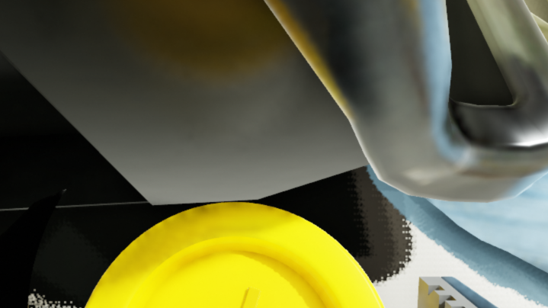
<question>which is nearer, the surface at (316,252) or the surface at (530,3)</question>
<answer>The surface at (316,252).</answer>
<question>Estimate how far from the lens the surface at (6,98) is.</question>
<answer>121 millimetres.</answer>
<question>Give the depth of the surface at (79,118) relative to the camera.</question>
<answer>76 millimetres.</answer>
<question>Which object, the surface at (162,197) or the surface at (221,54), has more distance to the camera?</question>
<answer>The surface at (162,197).</answer>
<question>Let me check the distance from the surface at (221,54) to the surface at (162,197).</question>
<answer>80 millimetres.</answer>
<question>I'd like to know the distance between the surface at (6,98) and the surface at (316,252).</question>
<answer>109 millimetres.</answer>
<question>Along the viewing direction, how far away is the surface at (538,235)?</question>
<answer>124 millimetres.</answer>
